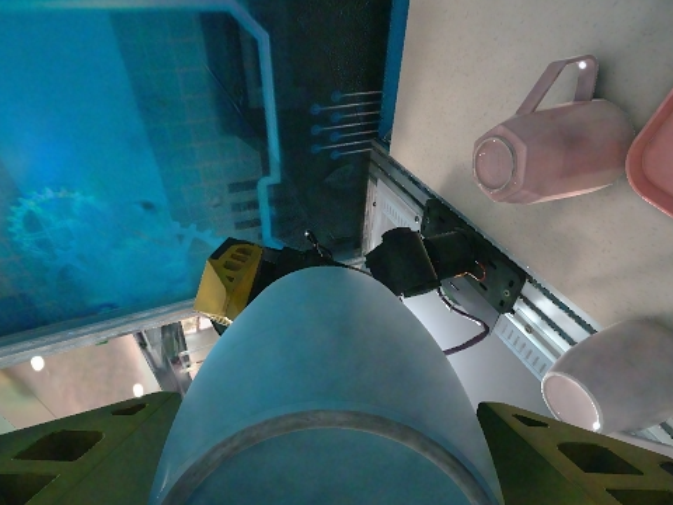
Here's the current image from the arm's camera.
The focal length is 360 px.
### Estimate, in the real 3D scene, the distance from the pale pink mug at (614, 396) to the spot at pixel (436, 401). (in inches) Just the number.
11.8

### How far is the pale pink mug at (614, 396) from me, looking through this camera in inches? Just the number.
10.7

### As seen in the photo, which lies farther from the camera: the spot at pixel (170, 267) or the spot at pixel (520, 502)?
spot at pixel (170, 267)

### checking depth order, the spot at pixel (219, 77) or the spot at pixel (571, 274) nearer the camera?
spot at pixel (571, 274)

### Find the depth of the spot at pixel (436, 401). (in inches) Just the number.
2.4

